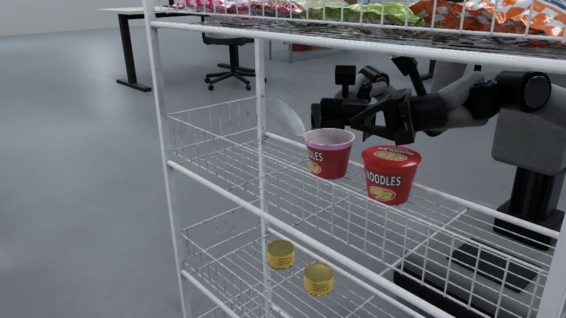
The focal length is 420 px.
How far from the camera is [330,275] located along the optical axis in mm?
877

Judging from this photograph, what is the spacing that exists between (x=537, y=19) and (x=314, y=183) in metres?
1.80

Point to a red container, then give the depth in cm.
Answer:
(386, 182), 65.6 cm

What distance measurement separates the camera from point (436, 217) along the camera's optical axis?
5.874 feet

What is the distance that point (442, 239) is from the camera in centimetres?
129.3

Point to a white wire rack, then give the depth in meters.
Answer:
(556, 271), 0.349 meters

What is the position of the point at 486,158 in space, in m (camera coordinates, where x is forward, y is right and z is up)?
(2.392, 1.150, 0.005)

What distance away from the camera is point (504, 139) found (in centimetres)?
111.3

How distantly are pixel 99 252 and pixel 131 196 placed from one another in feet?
1.51

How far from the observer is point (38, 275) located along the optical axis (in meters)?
1.47

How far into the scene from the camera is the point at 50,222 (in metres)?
1.80

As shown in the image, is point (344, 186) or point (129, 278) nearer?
point (129, 278)

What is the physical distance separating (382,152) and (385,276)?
0.87 meters

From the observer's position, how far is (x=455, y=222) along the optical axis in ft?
4.53

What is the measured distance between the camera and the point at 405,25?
39.4cm

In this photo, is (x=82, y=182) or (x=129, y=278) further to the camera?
(x=82, y=182)

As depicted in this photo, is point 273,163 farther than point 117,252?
Yes

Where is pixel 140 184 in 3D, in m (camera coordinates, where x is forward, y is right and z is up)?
(2.142, -0.721, -0.130)

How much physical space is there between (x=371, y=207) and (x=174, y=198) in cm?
118.5

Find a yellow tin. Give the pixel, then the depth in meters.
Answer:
(314, 276), 0.875 meters
